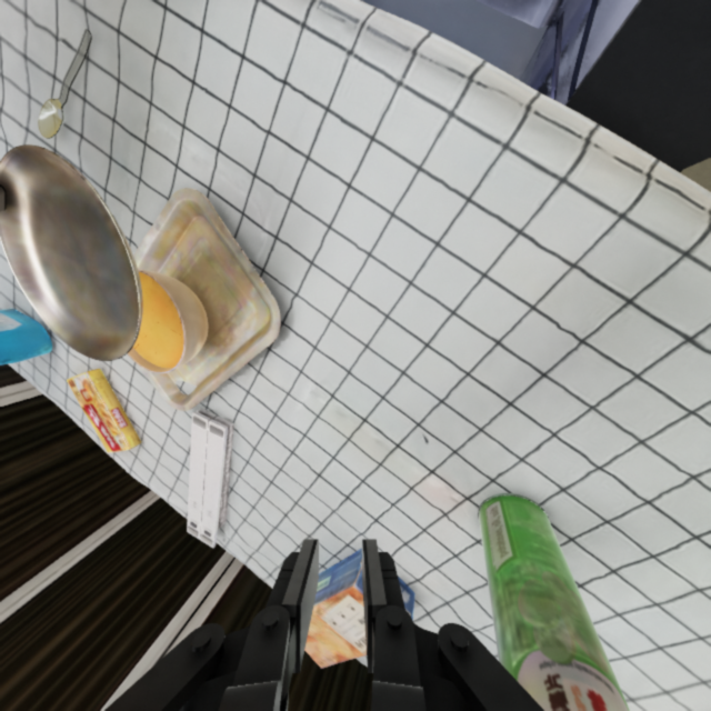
Nearer to camera: the yellow snack box at pixel (100,417), or the spoon at pixel (48,124)? -> the spoon
Nearer to camera: the long white slab at pixel (208,444), or the metal plate at pixel (87,253)? -> the metal plate
Nearer to camera: the spot at (340,517), or the spot at (501,389)? -> the spot at (501,389)
Nearer to camera: the spot at (101,693), or the spot at (312,487)? -> the spot at (312,487)
